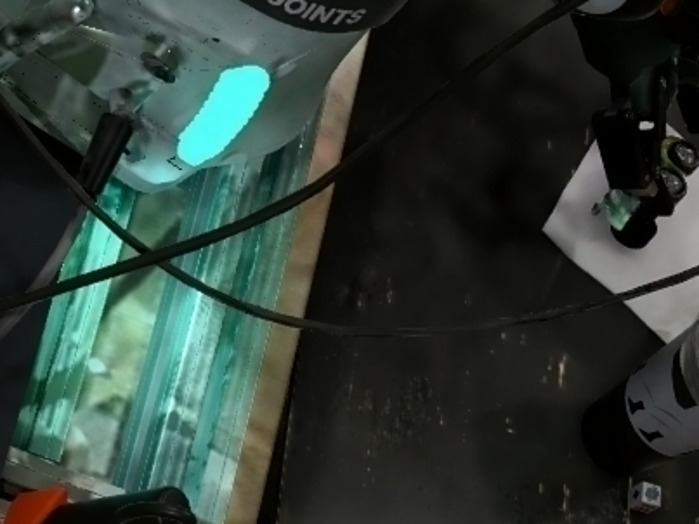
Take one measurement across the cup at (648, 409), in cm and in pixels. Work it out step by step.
Physical size ≈ 6.5 cm
Edge pixels: (629, 374), (676, 458)
Size in the image = √((676 - 629)² + (458 - 374)²) = 96 px
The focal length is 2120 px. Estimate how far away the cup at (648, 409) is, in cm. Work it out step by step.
Depth = focal length × physical size / size in the image = 2120 × 6.5 / 96 = 143.5 cm
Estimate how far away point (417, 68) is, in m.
1.503
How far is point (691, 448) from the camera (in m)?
1.422
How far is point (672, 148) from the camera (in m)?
1.535
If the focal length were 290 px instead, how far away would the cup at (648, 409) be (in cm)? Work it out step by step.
Depth = focal length × physical size / size in the image = 290 × 6.5 / 96 = 19.6 cm
